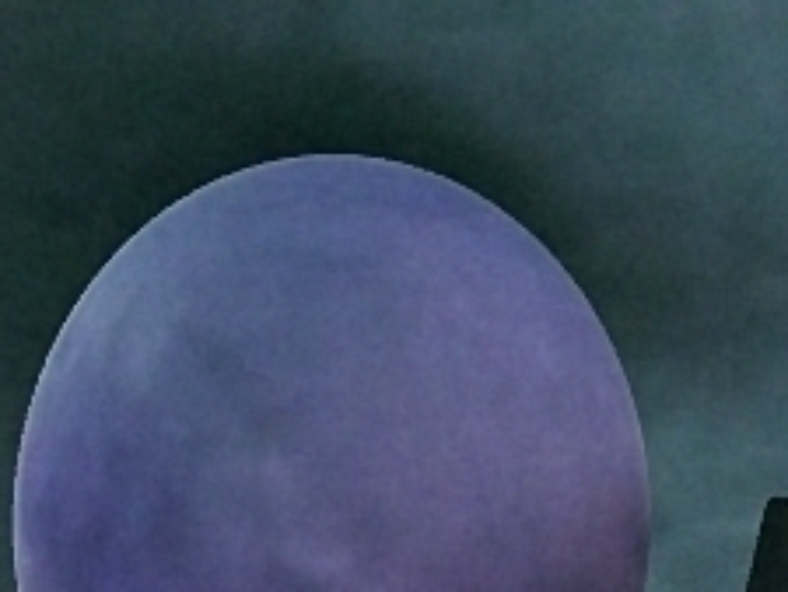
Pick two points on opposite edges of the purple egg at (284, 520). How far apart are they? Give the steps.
Actual size ≈ 5.3 cm
Opposite edges: (14, 520), (650, 520)
Apparent size = 650 - 14 = 636 px
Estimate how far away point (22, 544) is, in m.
0.103
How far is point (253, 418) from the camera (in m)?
0.089
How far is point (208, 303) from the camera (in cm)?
9.4
